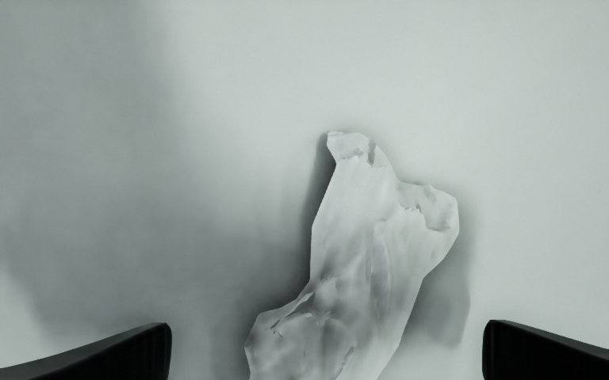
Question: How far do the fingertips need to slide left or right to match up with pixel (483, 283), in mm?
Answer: 56 mm right

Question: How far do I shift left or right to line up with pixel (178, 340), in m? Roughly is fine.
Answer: 0.05 m left

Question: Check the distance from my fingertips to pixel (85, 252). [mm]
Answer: About 90 mm

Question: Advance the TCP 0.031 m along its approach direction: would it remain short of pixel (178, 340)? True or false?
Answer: False

